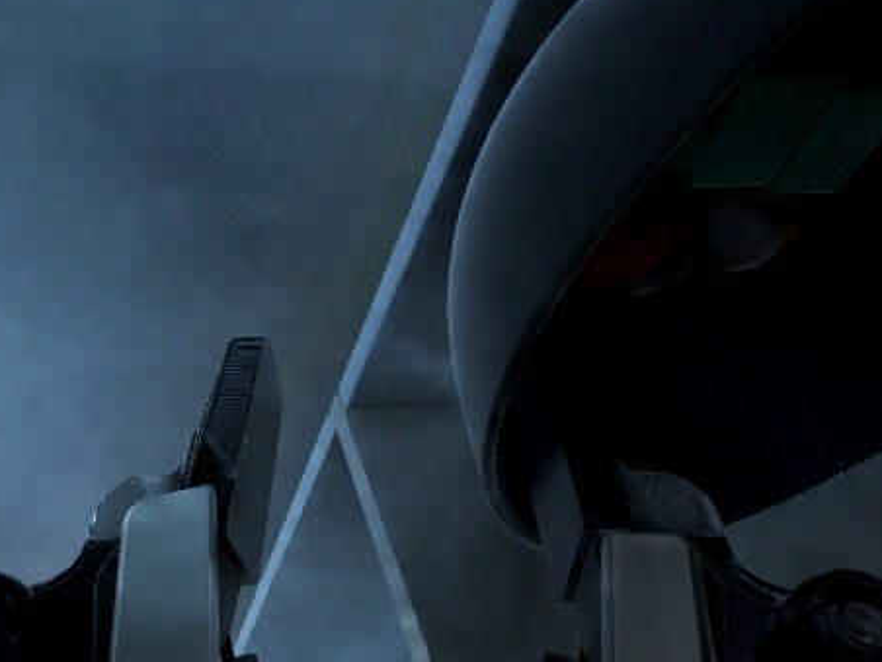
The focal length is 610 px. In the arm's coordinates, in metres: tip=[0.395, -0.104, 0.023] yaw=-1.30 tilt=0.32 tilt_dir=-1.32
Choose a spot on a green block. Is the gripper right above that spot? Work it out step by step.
Green block: pixel (820, 165)
Where the gripper would land: (274, 89)
Gap right in the picture ≈ 0.107 m
Gap up in the picture ≈ 0.011 m, ignoring height (the point only appears below the landing spot because of the viewpoint)
Picture right, in the arm's axes = (cos(yaw), sin(yaw)) = (cos(-1.30), sin(-1.30)) = (0.267, -0.964)
Picture up, in the arm's axes = (-sin(yaw), cos(yaw)) = (0.964, 0.267)
Move = gap right × picture right + gap up × picture up = 0.107 × (0.267, -0.964) + 0.011 × (0.964, 0.267) = (0.039, -0.100) m
Target = tip + move = (0.395, -0.104) + (0.039, -0.100) = (0.434, -0.204) m
Length of the move = √(0.039² + (-0.100)²) = 0.107 m
Lined up (within 0.02 m)? 0.107 ≥ 0.02, so no
